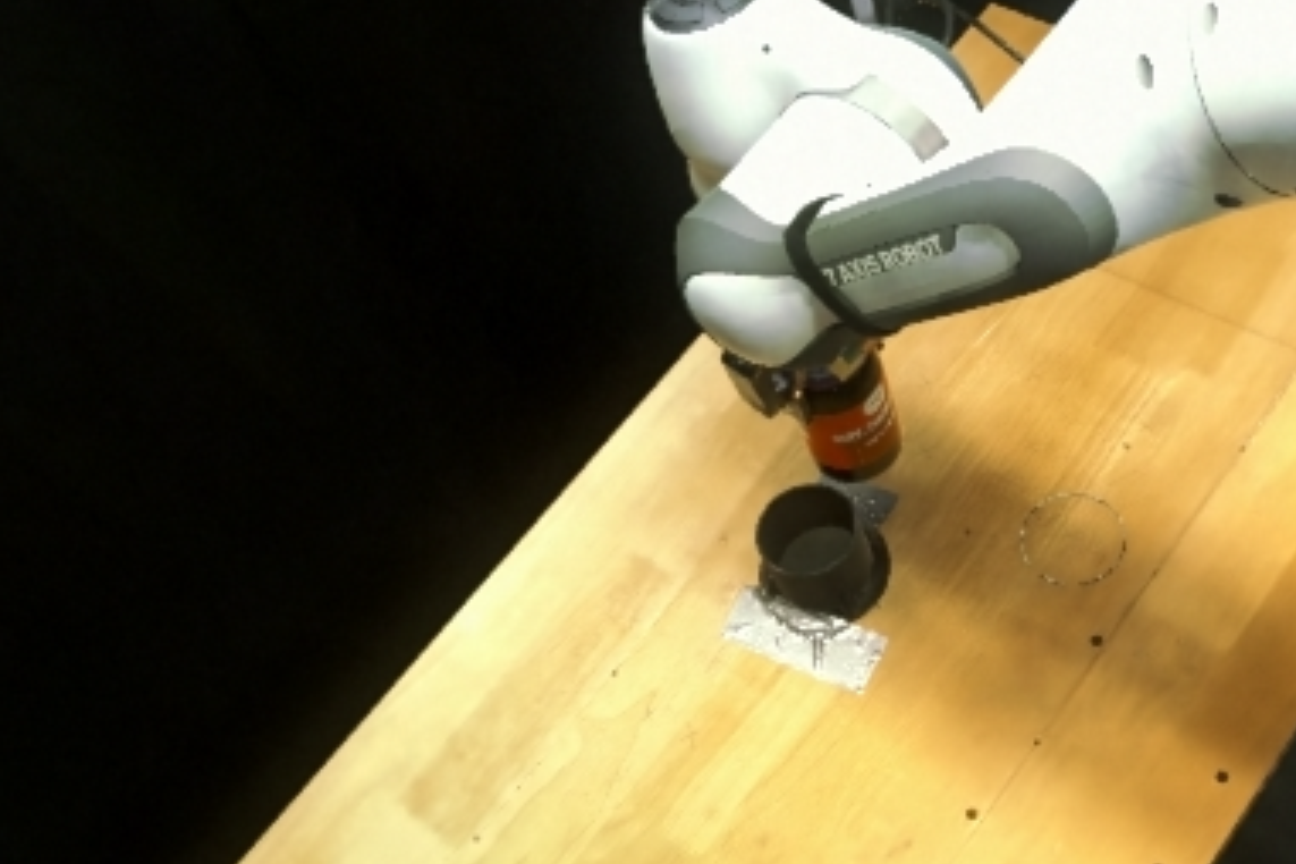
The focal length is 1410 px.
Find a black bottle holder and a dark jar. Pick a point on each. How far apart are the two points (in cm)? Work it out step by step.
Black bottle holder: at (821, 532), depth ~ 112.8 cm
Dark jar: at (838, 433), depth ~ 98.0 cm
Difference across the image ~ 7.3 cm
Depth difference = 112.8 - 98.0 = 14.8 cm
Distance = sqrt(difference across the image**2 + depth difference**2) = sqrt(7.3**2 + 14.8**2) = 16.5 cm
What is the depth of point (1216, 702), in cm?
100.2
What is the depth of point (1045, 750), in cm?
100.9
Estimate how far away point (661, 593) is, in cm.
113.3
